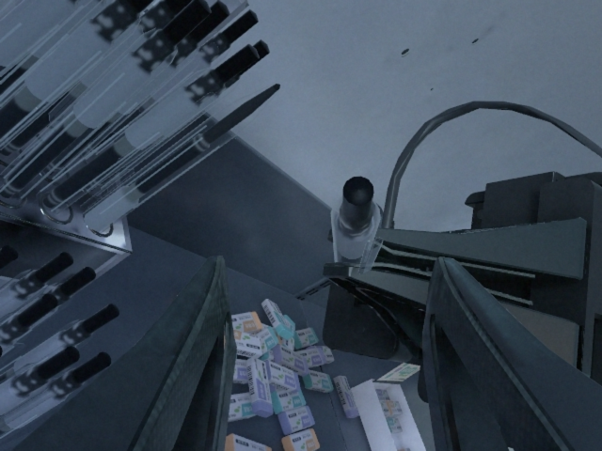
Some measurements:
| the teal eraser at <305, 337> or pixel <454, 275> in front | pixel <454, 275> |
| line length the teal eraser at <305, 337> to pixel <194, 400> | 55.7 cm |
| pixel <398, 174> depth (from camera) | 26.9 cm |
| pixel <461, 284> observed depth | 9.7 cm |
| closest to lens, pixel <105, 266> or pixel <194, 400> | pixel <194, 400> |
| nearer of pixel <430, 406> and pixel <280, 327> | pixel <430, 406> |
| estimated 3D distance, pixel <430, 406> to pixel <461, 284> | 2.8 cm |
